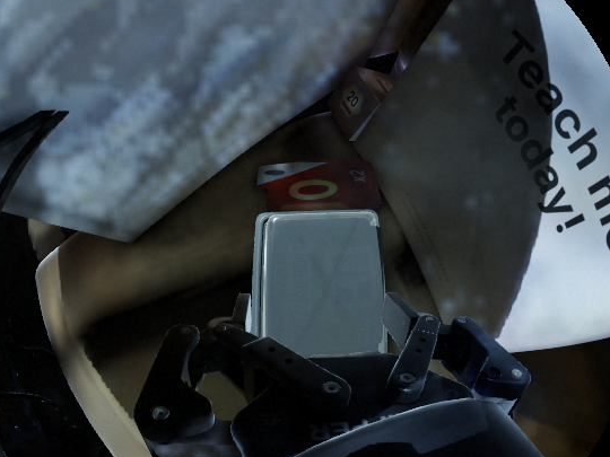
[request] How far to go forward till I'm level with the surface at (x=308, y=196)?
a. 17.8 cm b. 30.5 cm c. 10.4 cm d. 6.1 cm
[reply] d
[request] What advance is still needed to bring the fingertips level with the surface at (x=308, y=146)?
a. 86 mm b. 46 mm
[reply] a
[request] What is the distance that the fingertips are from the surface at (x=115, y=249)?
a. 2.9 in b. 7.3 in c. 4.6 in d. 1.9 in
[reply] b
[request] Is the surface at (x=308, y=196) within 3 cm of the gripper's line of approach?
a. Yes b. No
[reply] b
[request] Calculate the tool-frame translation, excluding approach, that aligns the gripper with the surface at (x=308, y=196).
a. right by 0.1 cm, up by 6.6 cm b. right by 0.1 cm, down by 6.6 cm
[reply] a
